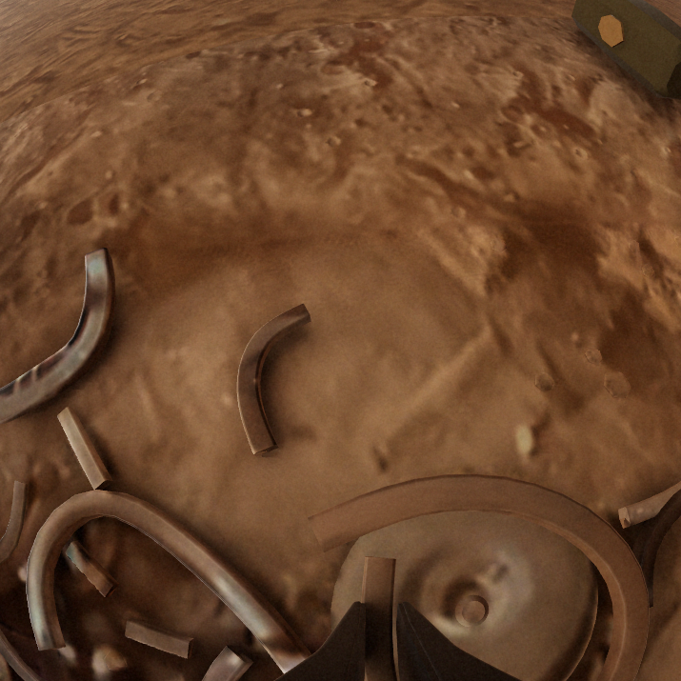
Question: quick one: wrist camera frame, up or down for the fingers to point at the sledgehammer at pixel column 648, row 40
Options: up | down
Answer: up

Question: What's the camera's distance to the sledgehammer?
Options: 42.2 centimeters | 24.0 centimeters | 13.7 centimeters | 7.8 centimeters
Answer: 24.0 centimeters

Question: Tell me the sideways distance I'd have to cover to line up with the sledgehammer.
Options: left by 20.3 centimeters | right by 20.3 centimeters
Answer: right by 20.3 centimeters

